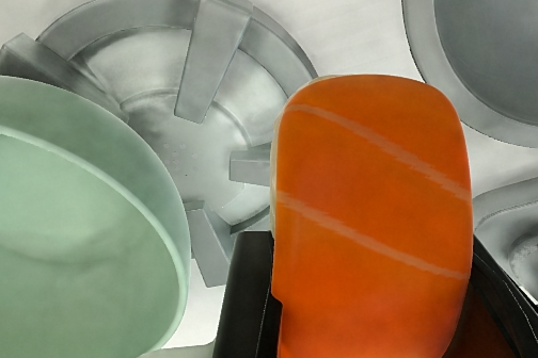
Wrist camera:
the tap knob at <534, 257> depth value ... 22 centimeters.
lateral correction for the tap knob at <534, 257> ... Right.
